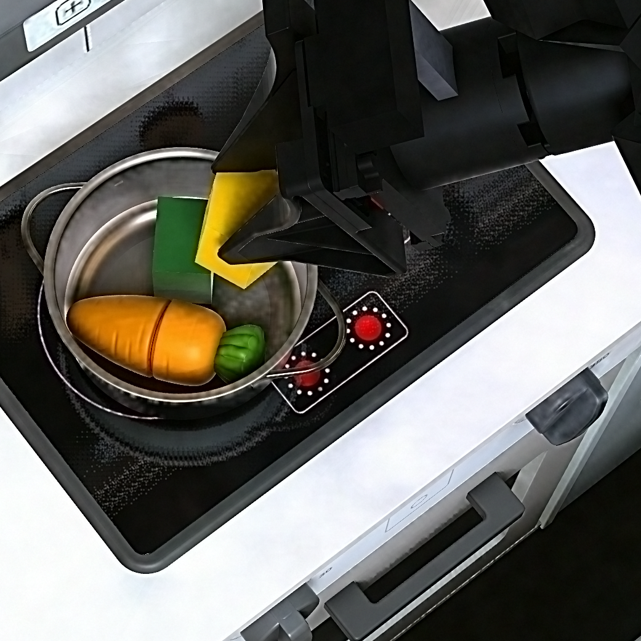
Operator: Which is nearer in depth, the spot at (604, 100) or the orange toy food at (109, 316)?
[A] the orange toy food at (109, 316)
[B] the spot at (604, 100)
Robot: [B]
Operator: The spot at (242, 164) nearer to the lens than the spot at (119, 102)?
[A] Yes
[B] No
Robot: [A]
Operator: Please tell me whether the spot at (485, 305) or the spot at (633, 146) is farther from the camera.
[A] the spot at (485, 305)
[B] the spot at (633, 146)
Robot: [A]
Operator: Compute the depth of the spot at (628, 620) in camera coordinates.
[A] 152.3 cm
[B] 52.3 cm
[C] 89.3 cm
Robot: [A]
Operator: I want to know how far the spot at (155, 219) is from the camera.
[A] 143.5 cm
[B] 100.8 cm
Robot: [B]
